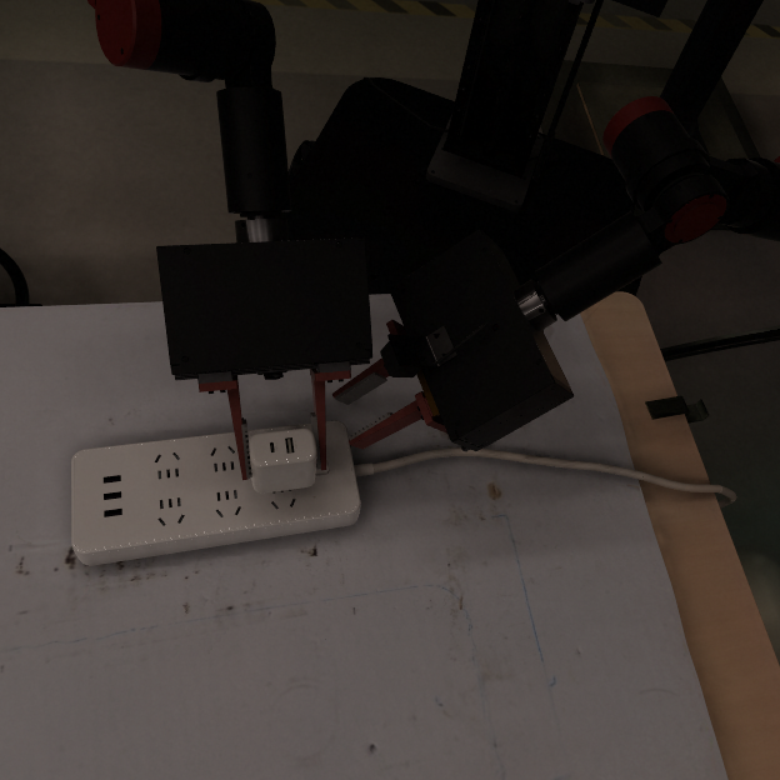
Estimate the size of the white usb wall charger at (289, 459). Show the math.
True span ≈ 4.6 cm
Endpoints: (251, 464), (317, 456)
Apparent span = √((317 − 251)² + (464 − 456)²) = 66 px
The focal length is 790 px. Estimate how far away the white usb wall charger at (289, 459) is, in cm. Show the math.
Depth = focal length × true span ÷ apparent span = 790 × 4.6 ÷ 66 = 55.1 cm
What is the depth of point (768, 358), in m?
1.717
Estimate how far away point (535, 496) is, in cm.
70.9
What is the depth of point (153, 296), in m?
1.469
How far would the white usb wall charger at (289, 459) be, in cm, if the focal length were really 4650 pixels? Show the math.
Depth = focal length × true span ÷ apparent span = 4650 × 4.6 ÷ 66 = 324.1 cm
